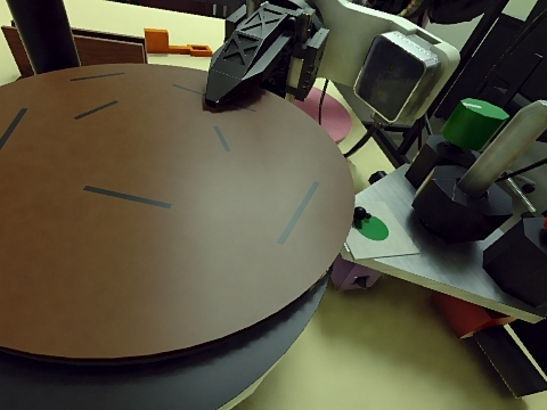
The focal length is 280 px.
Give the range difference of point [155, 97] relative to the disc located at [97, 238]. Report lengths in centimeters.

5

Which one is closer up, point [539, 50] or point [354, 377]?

point [354, 377]

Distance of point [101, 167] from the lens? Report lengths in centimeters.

9

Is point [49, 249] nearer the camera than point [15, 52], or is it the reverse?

point [49, 249]

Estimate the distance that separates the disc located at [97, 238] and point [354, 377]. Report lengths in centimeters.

12

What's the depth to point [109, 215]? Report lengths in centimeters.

7

